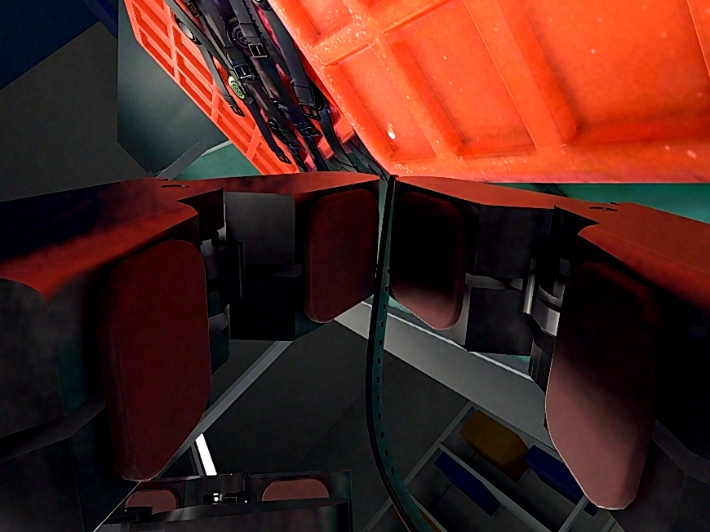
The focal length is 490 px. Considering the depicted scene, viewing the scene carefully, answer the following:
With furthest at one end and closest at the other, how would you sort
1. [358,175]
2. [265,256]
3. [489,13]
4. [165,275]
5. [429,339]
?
[429,339] > [489,13] > [358,175] > [265,256] > [165,275]

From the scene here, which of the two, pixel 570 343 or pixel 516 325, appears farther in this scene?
pixel 516 325

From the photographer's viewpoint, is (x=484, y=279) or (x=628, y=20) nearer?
(x=484, y=279)

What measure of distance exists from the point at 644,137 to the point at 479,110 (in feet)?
0.258

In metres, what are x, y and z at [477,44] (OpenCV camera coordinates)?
(0.048, -0.086, 0.188)

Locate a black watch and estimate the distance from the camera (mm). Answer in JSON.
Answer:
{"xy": [377, 327], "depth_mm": 136}

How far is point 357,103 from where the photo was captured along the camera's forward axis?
0.288m

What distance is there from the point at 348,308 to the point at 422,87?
144mm

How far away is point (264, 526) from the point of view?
0.396ft

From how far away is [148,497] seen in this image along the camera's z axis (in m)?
0.223

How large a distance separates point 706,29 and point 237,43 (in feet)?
1.376

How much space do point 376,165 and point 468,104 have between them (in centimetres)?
24.2

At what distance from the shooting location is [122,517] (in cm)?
11.9

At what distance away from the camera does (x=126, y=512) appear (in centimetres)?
12.9

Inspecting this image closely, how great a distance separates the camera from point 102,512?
5.9cm

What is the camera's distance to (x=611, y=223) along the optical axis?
0.250 feet

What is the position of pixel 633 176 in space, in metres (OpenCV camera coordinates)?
(0.095, -0.031, 0.163)

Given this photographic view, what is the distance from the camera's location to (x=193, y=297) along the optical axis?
0.235 feet
